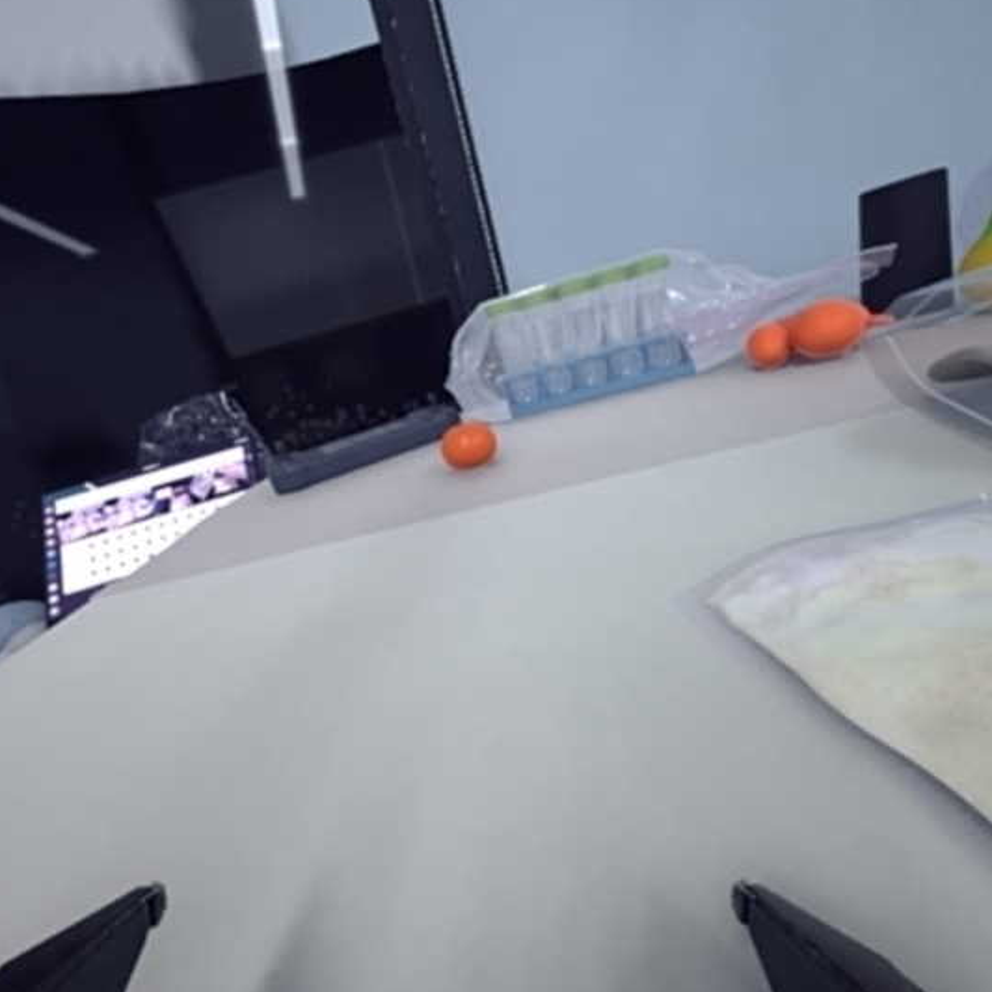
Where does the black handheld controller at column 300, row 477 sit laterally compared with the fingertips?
Looks like 5.9 inches left.

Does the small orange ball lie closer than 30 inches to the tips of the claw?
yes

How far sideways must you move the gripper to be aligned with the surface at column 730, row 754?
That's 2.4 inches right.

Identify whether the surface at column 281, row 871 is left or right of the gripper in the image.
Left, judging by the image.

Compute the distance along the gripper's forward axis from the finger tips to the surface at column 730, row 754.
Looks like 1.3 inches.

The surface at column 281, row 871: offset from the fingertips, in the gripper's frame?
It's 1.5 inches left, 1.1 inches down and 1.3 inches forward in the gripper's frame.

